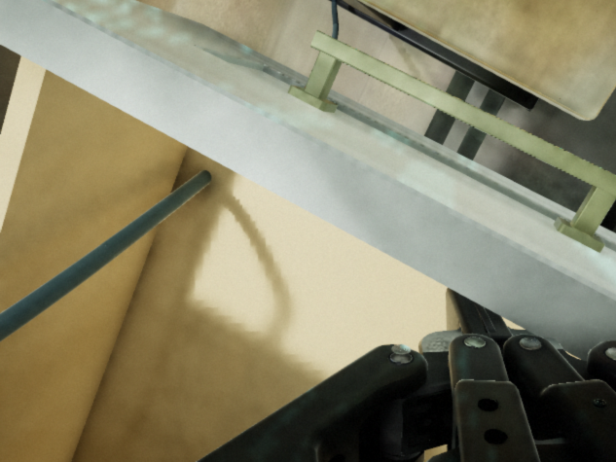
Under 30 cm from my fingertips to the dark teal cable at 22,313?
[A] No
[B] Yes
B
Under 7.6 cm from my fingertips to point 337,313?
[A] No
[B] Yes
A
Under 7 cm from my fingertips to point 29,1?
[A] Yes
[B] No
B
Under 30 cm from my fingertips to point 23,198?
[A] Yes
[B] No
A
